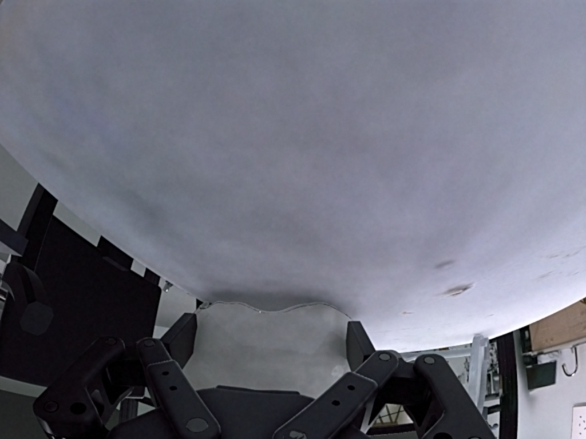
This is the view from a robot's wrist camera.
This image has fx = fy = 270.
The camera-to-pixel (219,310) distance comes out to 142 mm.
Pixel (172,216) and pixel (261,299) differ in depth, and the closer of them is pixel (172,216).
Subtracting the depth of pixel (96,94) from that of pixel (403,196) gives 25 mm.
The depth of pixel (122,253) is 535 mm.
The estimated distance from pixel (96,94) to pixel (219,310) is 128 mm.
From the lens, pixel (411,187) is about 62 mm away.
